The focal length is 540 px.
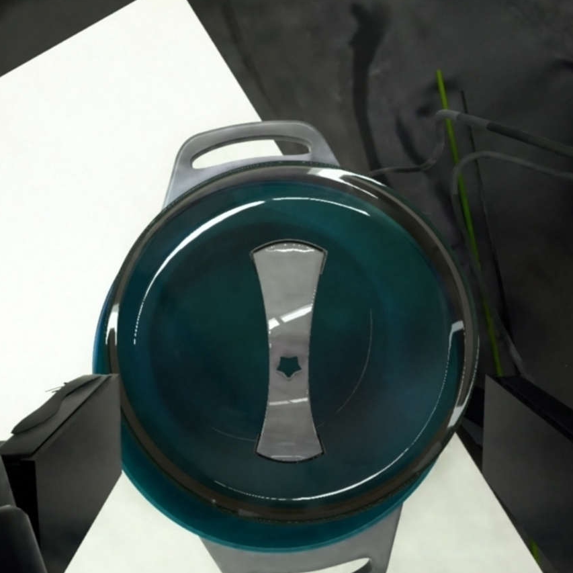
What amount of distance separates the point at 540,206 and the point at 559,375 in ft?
1.085

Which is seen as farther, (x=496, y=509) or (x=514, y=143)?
(x=514, y=143)

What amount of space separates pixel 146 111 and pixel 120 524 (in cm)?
18.5

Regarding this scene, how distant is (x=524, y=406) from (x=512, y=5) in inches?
46.97

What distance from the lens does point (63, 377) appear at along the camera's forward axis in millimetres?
238

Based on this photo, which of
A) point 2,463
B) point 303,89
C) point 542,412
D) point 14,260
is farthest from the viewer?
point 303,89

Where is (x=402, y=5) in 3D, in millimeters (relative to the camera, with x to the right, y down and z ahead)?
(227, -550, 1036)

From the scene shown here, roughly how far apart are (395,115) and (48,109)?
89.3 centimetres

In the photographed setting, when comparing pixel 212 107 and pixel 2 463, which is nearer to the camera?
pixel 2 463

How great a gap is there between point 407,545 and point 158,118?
8.88 inches

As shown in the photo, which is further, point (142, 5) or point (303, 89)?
point (303, 89)

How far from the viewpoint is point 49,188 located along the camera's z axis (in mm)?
237

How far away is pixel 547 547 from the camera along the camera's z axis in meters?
0.085

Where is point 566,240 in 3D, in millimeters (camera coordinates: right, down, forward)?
(548, -91, 1059)

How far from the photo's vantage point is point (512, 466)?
97 millimetres

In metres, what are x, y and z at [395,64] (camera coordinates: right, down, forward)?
(0.212, -0.432, 1.034)

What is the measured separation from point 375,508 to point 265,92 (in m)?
0.951

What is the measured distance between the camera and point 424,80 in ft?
3.406

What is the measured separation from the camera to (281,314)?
0.145 m

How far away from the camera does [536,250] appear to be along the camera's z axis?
105.4cm

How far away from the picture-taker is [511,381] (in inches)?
4.00

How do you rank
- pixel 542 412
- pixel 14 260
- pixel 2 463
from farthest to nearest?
pixel 14 260
pixel 542 412
pixel 2 463

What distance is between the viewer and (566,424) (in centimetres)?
8.1
